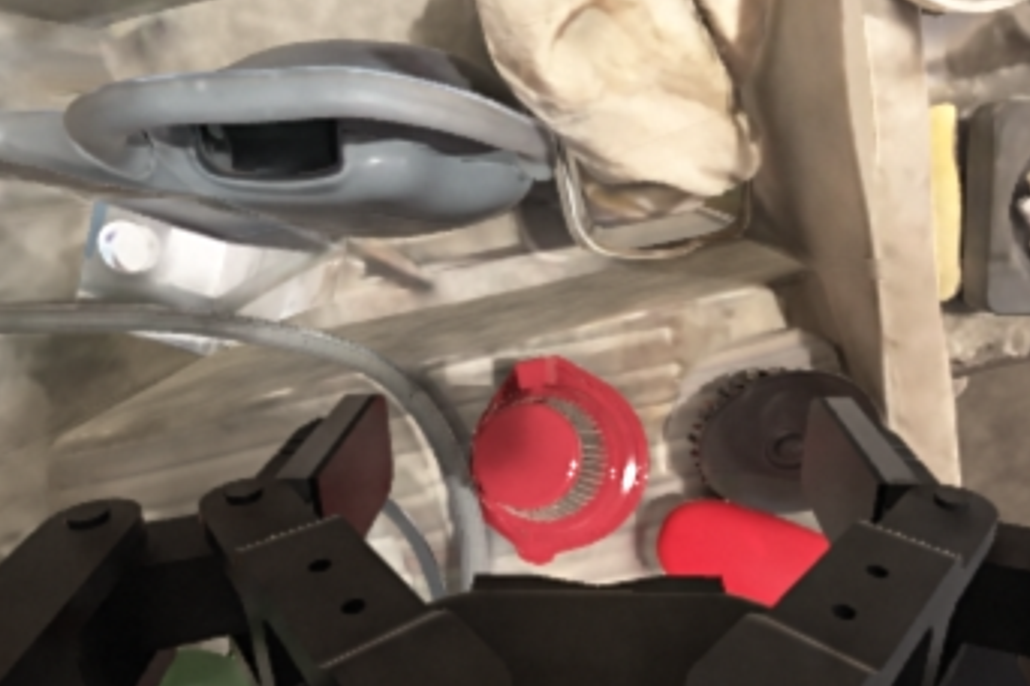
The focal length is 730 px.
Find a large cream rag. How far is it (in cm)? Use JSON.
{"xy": [630, 103], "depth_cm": 39.5}
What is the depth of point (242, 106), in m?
0.31
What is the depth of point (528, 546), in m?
0.39
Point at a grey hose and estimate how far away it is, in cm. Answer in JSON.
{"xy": [25, 317], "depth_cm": 33.3}
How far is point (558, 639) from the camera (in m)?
0.08
